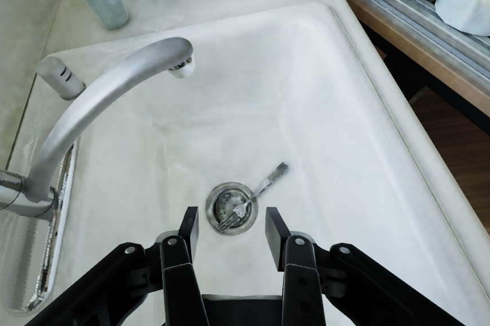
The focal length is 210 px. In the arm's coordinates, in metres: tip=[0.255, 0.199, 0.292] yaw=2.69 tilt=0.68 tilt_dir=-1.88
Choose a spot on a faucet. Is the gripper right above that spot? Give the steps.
Faucet: at (32, 229)
Where the gripper would land: (241, 240)
Error right in the image: about -0.252 m
Error up in the image: about 0.003 m
Image right, in the arm's axes = (cos(yaw), sin(yaw)) = (cos(2.69), sin(2.69)) = (-0.900, 0.436)
Image up, in the arm's axes = (-sin(yaw), cos(yaw)) = (-0.436, -0.900)
Move = error right * image right + error up * image up = -0.252 * (-0.900, 0.436) + 0.003 * (-0.436, -0.900) = (0.225, -0.113) m
New position = tip + move = (0.255, 0.199) + (0.225, -0.113) = (0.480, 0.086) m
Length of the move = sqrt(0.225^2 + (-0.113)^2) = 0.252 m
Lined up (within 0.02 m)? 0.252 >= 0.02, so no
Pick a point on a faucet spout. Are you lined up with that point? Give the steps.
Faucet spout: at (46, 163)
Where the gripper would land: (241, 240)
Error right in the image: about -0.179 m
Error up in the image: about 0.057 m
Image right, in the arm's axes = (cos(yaw), sin(yaw)) = (cos(2.69), sin(2.69)) = (-0.900, 0.436)
Image up, in the arm's axes = (-sin(yaw), cos(yaw)) = (-0.436, -0.900)
Move = error right * image right + error up * image up = -0.179 * (-0.900, 0.436) + 0.057 * (-0.436, -0.900) = (0.136, -0.129) m
New position = tip + move = (0.255, 0.199) + (0.136, -0.129) = (0.391, 0.070) m
Length of the move = sqrt(0.136^2 + (-0.129)^2) = 0.187 m
Lined up (within 0.02 m)? 0.187 >= 0.02, so no
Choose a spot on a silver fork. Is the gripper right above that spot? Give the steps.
Silver fork: at (275, 175)
Where the gripper would land: (241, 240)
Error right in the image: about 0.080 m
Error up in the image: about 0.135 m
Image right, in the arm's axes = (cos(yaw), sin(yaw)) = (cos(2.69), sin(2.69)) = (-0.900, 0.436)
Image up, in the arm's axes = (-sin(yaw), cos(yaw)) = (-0.436, -0.900)
Move = error right * image right + error up * image up = 0.080 * (-0.900, 0.436) + 0.135 * (-0.436, -0.900) = (-0.131, -0.087) m
New position = tip + move = (0.255, 0.199) + (-0.131, -0.087) = (0.124, 0.112) m
Length of the move = sqrt((-0.131)^2 + (-0.087)^2) = 0.157 m
Lined up (within 0.02 m)? 0.157 >= 0.02, so no
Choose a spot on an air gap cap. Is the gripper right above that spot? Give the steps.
Air gap cap: at (67, 85)
Where the gripper would land: (241, 240)
Error right in the image: about -0.266 m
Error up in the image: about 0.228 m
Image right, in the arm's axes = (cos(yaw), sin(yaw)) = (cos(2.69), sin(2.69)) = (-0.900, 0.436)
Image up, in the arm's axes = (-sin(yaw), cos(yaw)) = (-0.436, -0.900)
Move = error right * image right + error up * image up = -0.266 * (-0.900, 0.436) + 0.228 * (-0.436, -0.900) = (0.140, -0.321) m
New position = tip + move = (0.255, 0.199) + (0.140, -0.321) = (0.395, -0.122) m
Length of the move = sqrt(0.140^2 + (-0.321)^2) = 0.350 m
Lined up (within 0.02 m)? 0.350 >= 0.02, so no
